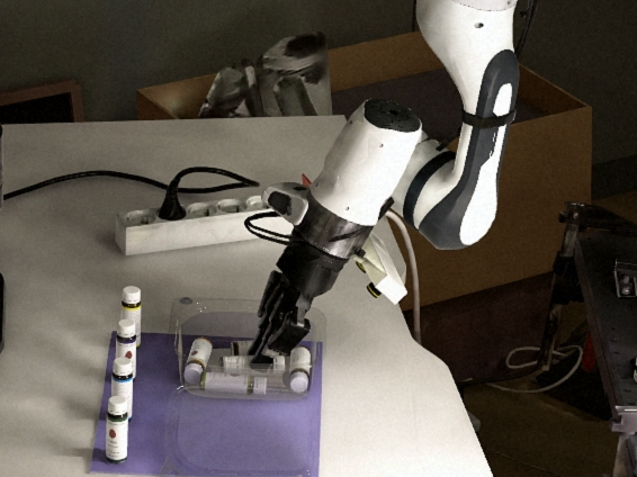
What distance separates the black power cord at x=35, y=186 from point x=491, y=119? Roughly is fine. Say it as you would aloud.

eighty-three centimetres

How far would I have to move to get from point x=480, y=289 to point x=359, y=308 in a straight line? Roughly is fine. Say it as you would aloud.

one hundred twenty centimetres

What is the distance between the camera and point x=491, y=119? Roughly is fine. Say it as you would aloud.

three hundred thirty centimetres

Work out how far point x=170, y=308 is from the camera's viewpoint. Roughly is fine. Say it as you would aloud.

three hundred sixty-two centimetres

Which one is farther, camera-wise: point x=407, y=471 or the black power cord at x=35, y=186?

the black power cord at x=35, y=186

depth check: point x=359, y=308 beyond point x=395, y=48? (yes/no)

no

Which is nearest the camera out of point x=403, y=473 and point x=480, y=289?

point x=403, y=473

